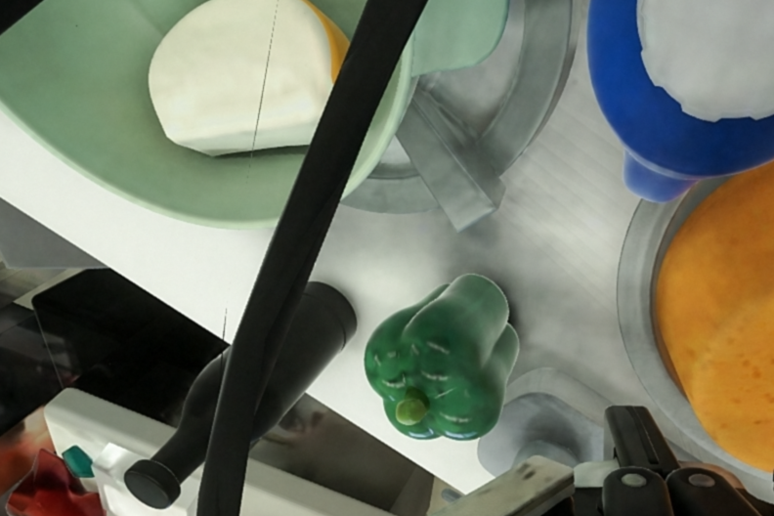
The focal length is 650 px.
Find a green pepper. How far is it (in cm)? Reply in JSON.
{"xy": [456, 358], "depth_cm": 19.9}
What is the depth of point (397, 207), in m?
0.226
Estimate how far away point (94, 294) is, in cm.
131.8
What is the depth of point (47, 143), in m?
0.168
